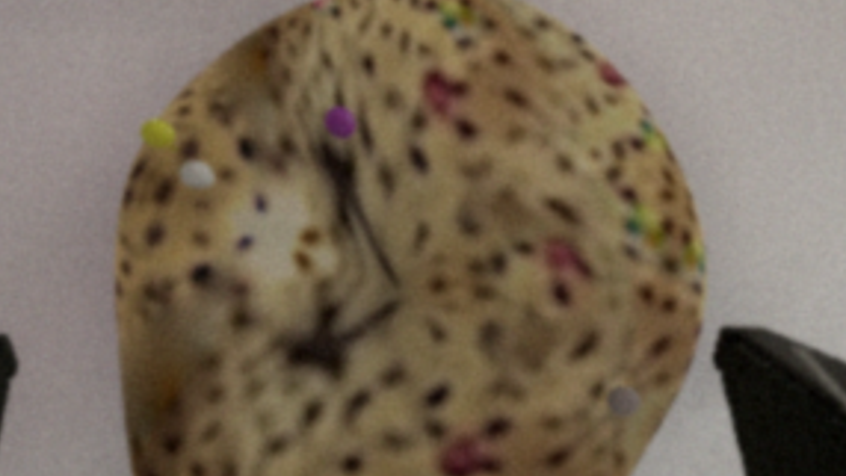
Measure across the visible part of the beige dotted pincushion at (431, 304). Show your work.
True size ≈ 7.3 cm
Endpoints: (118, 335), (706, 277)
Apparent size = √((706 - 118)² + (335 - 277)²) = 591 px
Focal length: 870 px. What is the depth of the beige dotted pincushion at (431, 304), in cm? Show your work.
Depth = focal length × true size / apparent size = 870 × 7.3 / 591 = 10.7 cm
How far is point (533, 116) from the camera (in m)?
0.11
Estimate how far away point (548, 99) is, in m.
0.11
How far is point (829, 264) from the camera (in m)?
0.13
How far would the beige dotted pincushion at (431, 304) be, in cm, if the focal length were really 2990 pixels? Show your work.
Depth = focal length × true size / apparent size = 2990 × 7.3 / 591 = 36.9 cm
